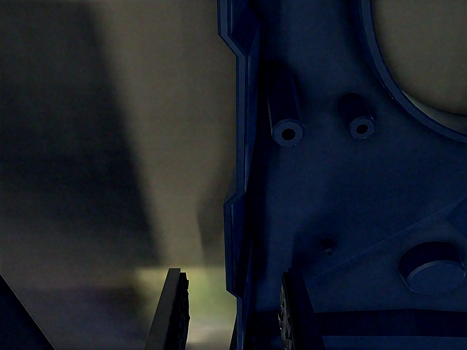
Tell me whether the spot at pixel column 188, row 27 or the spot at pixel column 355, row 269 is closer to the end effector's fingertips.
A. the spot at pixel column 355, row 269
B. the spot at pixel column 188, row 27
A
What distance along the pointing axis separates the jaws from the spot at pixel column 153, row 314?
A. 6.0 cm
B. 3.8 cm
B
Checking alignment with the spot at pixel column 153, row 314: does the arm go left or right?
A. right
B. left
B
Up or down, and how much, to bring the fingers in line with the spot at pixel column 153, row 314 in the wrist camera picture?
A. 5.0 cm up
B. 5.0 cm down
B
